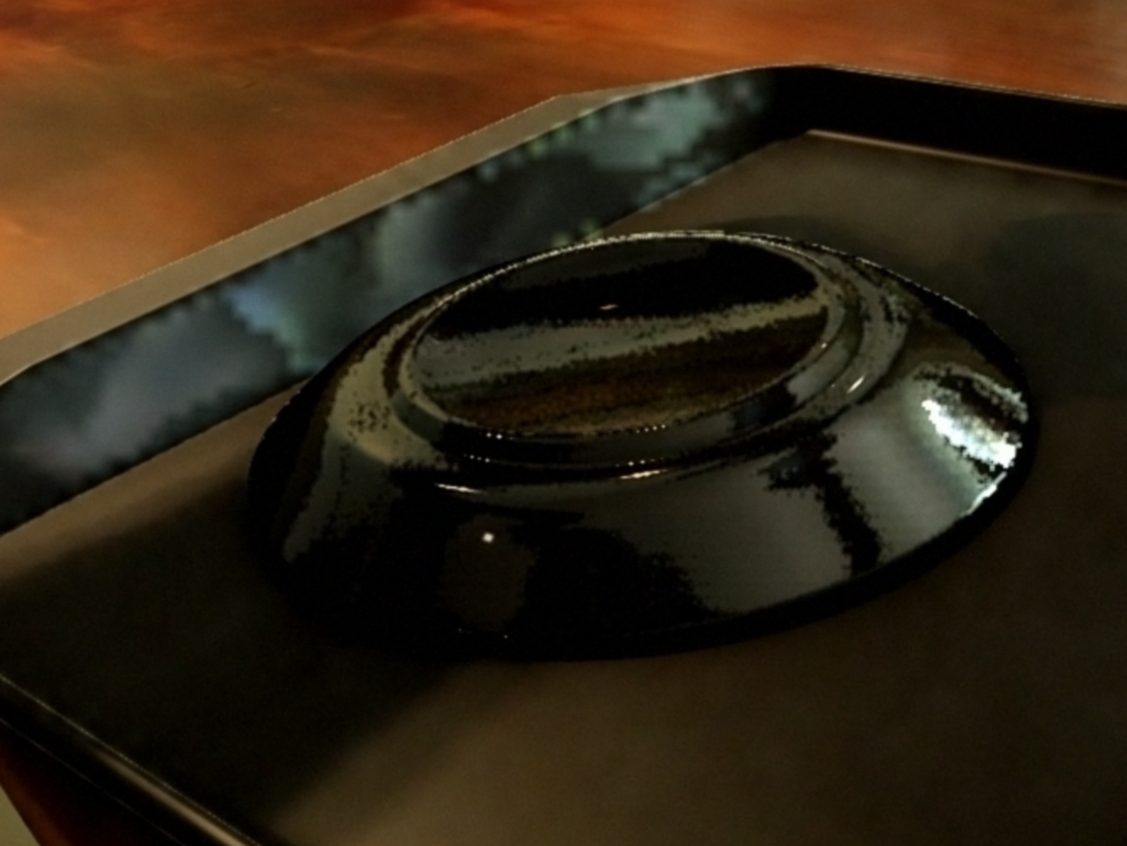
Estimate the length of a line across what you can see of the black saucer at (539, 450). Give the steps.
True span ≈ 14.9 cm
Edge pixels: (247, 499), (1026, 379)
Apparent span = √((1026 − 247)² + (499 − 379)²) = 788 px
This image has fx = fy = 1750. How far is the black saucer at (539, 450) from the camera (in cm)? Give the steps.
Depth = focal length × true span ÷ apparent span = 1750 × 14.9 ÷ 788 = 33.1 cm
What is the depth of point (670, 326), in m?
0.339
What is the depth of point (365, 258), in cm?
40.6
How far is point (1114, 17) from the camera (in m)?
0.564
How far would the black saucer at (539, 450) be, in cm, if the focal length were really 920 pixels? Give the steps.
Depth = focal length × true span ÷ apparent span = 920 × 14.9 ÷ 788 = 17.4 cm
